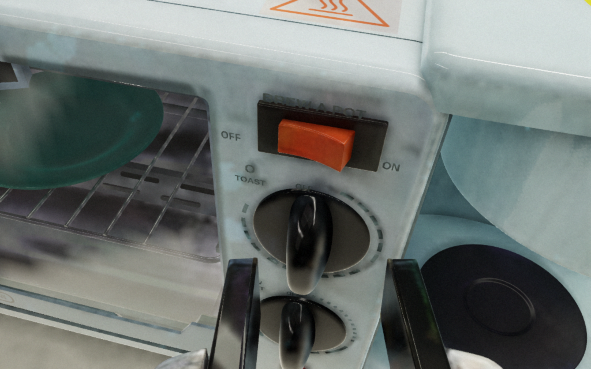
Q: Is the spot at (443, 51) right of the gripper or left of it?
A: right
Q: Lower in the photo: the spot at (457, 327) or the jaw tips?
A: the spot at (457, 327)
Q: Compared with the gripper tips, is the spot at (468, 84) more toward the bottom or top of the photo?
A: top
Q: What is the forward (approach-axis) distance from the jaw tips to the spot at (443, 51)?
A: 11 mm
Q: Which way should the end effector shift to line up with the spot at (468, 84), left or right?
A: right
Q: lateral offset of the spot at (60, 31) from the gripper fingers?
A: left 63 mm
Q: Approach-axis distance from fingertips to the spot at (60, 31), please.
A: 28 mm
